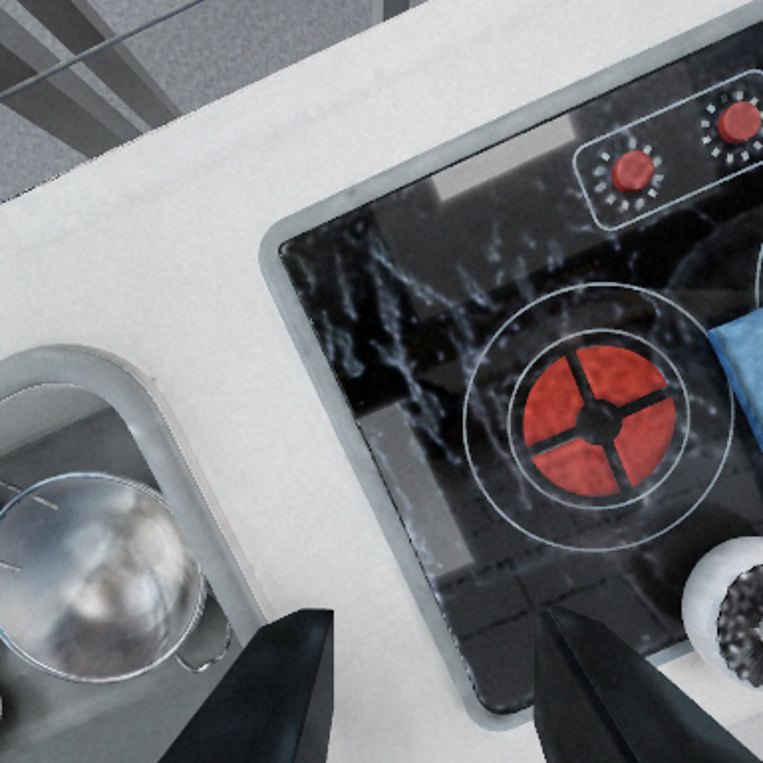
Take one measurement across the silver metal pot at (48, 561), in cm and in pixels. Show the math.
Physical span ~ 9.9 cm
Edges: (39, 480), (137, 677)
Span in pixels = sqrt((137 - 39)**2 + (677 - 480)**2) = 220 px
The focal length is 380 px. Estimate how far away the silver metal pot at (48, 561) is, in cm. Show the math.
Depth = focal length * physical span / span in pixels = 380 * 9.9 / 220 = 17.1 cm
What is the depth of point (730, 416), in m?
0.13
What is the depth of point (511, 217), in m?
0.13
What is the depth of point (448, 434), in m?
0.13
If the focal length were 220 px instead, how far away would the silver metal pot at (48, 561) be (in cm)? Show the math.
Depth = focal length * physical span / span in pixels = 220 * 9.9 / 220 = 9.9 cm
